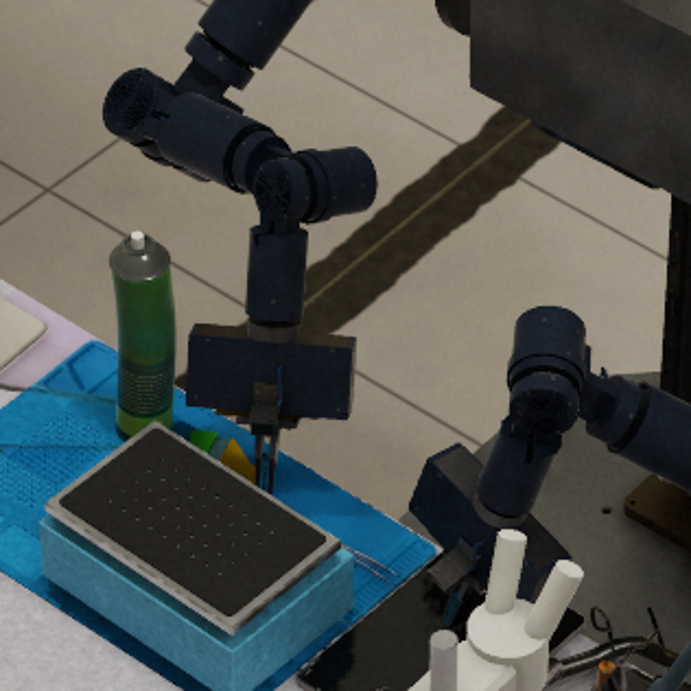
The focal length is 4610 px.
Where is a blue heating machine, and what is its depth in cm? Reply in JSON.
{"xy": [193, 556], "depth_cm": 433.8}
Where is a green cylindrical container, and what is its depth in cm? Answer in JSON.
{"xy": [151, 396], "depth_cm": 455.2}
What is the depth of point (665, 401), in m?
4.19
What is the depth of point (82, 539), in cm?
439.1
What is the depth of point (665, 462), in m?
4.20
